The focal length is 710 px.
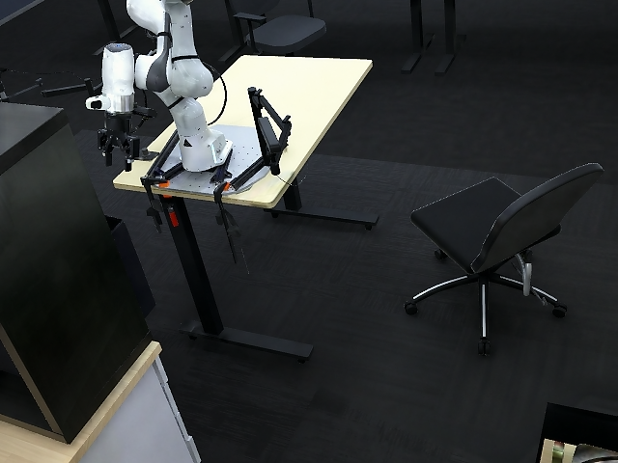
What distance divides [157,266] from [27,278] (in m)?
2.18

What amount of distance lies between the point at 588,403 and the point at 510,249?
0.66 meters

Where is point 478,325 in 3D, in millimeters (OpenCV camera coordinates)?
(742, 412, 3113)

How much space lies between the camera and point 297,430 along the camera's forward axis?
2813 mm

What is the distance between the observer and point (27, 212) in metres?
1.59

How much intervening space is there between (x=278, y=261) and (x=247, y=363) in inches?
27.05

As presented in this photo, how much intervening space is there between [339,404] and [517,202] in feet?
3.65

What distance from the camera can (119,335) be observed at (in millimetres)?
1949

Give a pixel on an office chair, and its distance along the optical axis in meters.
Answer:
[489,235], 2.516 meters

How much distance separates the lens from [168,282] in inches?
144.43

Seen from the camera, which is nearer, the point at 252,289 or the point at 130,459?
the point at 130,459

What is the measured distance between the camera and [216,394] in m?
3.02

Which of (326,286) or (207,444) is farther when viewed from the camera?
(326,286)

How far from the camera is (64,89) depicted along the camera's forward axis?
2510 mm

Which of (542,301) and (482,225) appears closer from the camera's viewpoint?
(542,301)

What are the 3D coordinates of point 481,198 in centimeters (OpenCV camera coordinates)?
(74.3, -14.4, 306.7)

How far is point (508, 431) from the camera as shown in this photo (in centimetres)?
266.7

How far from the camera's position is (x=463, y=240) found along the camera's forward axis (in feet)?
9.40
